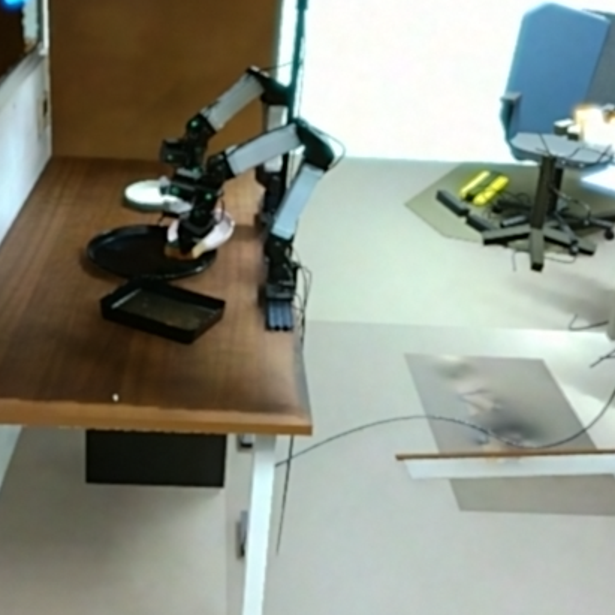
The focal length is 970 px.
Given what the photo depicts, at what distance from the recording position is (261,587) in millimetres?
2218

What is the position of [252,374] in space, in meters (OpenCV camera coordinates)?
(-0.123, 0.146, 2.127)

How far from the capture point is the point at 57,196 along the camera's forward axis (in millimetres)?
2987

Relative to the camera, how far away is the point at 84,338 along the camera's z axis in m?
2.20

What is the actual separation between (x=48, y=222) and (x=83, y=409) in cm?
101.5

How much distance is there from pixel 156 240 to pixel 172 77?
785mm

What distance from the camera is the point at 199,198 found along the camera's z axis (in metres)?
2.33

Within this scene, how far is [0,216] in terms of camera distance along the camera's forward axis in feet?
8.61

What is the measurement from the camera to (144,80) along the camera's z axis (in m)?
3.24

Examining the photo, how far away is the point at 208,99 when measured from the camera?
10.807ft

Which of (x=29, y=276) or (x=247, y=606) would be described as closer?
(x=247, y=606)

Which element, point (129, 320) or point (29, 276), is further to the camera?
point (29, 276)

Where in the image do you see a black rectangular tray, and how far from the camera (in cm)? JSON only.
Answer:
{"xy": [181, 320], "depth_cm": 230.0}

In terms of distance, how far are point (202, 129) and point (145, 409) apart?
98.2cm

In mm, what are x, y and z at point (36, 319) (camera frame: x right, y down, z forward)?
(-642, 29, 2259)

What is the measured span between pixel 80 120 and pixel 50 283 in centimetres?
105.5

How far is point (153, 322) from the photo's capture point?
2.22 m
